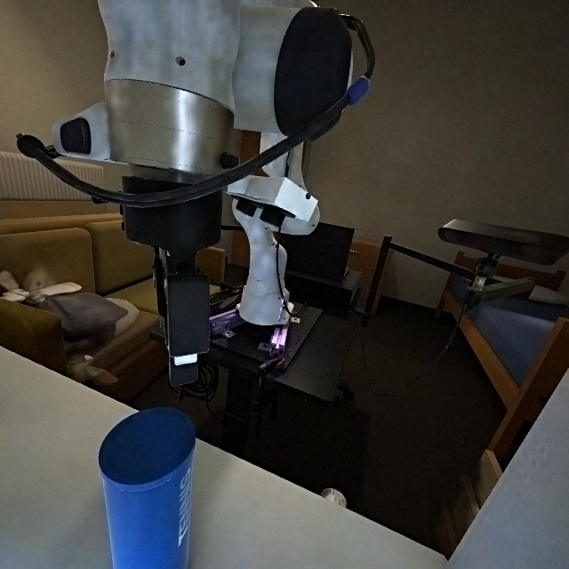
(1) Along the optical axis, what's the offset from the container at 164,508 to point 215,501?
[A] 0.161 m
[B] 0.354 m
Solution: A
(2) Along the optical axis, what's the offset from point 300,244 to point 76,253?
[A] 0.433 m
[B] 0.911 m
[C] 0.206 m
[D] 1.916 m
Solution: C
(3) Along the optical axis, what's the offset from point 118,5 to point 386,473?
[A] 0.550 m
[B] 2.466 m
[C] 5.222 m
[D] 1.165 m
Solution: D
